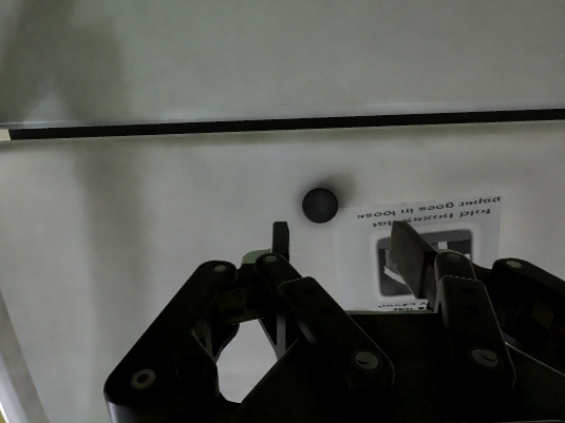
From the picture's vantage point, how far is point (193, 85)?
23.8 centimetres

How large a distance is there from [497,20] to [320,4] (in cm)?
12.4

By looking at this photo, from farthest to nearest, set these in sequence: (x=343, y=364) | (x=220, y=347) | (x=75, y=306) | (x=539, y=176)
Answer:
(x=75, y=306) > (x=539, y=176) > (x=220, y=347) > (x=343, y=364)

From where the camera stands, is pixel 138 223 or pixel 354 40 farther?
pixel 138 223

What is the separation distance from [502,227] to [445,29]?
16.2 cm

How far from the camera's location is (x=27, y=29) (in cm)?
22.6

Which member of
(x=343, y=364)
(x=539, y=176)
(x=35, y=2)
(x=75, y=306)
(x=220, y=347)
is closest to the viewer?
(x=343, y=364)

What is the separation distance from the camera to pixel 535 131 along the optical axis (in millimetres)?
251

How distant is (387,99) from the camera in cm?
24.2

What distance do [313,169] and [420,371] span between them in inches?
7.61

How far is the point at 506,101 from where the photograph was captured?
0.802 ft

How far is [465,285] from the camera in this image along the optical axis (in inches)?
3.86

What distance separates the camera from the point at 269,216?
26.7cm

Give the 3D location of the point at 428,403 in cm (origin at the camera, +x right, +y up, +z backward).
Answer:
(3.0, -4.0, -6.9)

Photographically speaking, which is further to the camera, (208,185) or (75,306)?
(75,306)

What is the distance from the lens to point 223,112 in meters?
0.244

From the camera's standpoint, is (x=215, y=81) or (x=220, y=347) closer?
(x=220, y=347)

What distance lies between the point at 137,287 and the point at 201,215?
88 millimetres

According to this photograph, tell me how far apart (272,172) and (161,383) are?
0.199m

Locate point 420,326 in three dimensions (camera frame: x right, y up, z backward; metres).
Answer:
(0.038, -0.032, -0.091)

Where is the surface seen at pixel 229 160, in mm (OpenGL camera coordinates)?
(-41, 40, -254)

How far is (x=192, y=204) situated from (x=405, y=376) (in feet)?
0.713

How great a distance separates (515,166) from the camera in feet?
0.845
